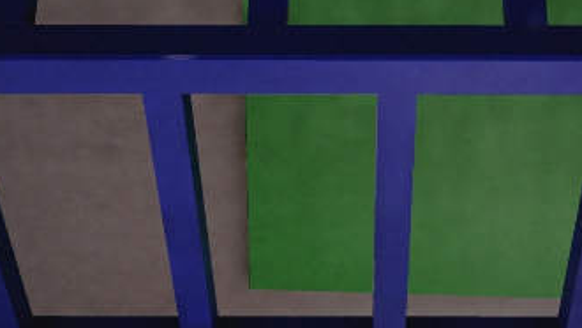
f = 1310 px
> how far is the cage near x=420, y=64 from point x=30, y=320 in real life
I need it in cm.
~5.1 centimetres
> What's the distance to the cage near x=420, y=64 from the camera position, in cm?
~9.8 centimetres
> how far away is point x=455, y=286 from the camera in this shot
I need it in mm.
~332 millimetres
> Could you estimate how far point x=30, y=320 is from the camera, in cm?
~12.8 centimetres
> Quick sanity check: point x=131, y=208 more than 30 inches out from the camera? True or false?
False
